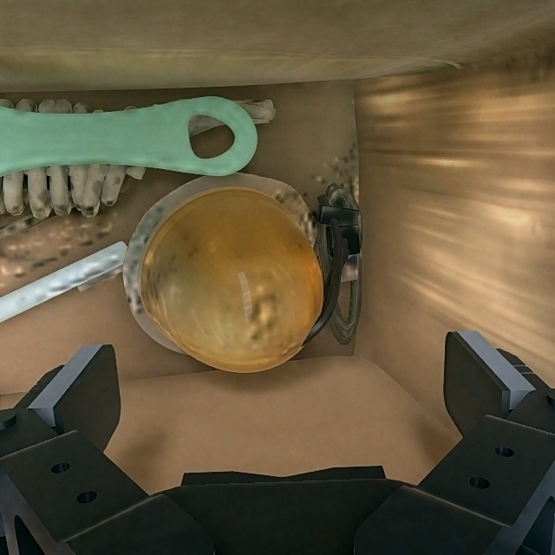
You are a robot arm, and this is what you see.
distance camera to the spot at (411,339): 227 mm
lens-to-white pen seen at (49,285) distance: 233 mm
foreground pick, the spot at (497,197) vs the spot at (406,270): The spot at (497,197)
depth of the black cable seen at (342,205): 261 mm
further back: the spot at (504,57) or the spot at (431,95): The spot at (431,95)
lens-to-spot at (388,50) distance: 161 mm
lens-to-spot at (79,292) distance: 246 mm
